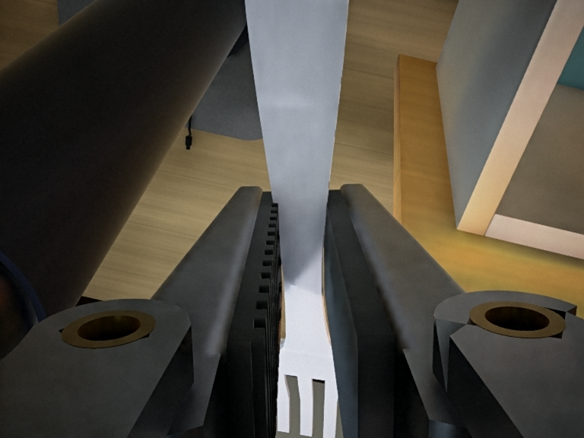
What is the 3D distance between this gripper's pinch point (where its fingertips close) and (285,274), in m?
0.006

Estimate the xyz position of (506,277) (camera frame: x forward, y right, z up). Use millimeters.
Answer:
(359, 124, -34)

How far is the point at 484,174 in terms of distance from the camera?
362 millimetres

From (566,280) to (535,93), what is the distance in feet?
0.38

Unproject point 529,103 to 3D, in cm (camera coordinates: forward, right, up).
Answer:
(33.3, 12.8, 6.2)

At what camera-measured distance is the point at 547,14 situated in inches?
12.19

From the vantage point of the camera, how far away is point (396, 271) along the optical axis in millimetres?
64

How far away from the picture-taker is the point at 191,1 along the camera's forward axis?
0.79 m

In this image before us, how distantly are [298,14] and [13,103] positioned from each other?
46.9 centimetres

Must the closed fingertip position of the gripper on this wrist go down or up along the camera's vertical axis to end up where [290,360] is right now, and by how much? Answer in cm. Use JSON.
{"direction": "down", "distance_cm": 3.0}

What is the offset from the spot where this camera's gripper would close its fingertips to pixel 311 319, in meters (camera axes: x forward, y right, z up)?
(0.008, 0.002, -0.015)

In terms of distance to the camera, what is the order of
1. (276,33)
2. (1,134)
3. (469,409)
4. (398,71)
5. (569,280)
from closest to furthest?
(469,409), (276,33), (569,280), (1,134), (398,71)

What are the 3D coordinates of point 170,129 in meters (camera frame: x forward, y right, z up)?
(0.659, -0.129, 0.095)

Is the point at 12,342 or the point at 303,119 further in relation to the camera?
the point at 12,342

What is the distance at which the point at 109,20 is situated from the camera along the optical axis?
0.66m

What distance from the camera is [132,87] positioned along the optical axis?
594mm

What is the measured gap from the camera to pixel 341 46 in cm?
8.3

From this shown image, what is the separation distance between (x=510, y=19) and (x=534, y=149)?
0.12 m

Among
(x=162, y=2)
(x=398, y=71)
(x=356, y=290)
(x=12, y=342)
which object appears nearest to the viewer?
(x=356, y=290)

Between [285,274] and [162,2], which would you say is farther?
[162,2]

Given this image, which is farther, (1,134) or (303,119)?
(1,134)

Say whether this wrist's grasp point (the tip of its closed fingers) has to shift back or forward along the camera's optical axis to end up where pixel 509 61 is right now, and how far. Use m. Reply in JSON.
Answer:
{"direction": "forward", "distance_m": 0.246}

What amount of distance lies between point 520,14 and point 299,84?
0.32m

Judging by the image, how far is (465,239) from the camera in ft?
1.25

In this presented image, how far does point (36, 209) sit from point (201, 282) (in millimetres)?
405

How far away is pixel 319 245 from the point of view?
105mm

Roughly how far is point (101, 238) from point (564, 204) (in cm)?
34.7
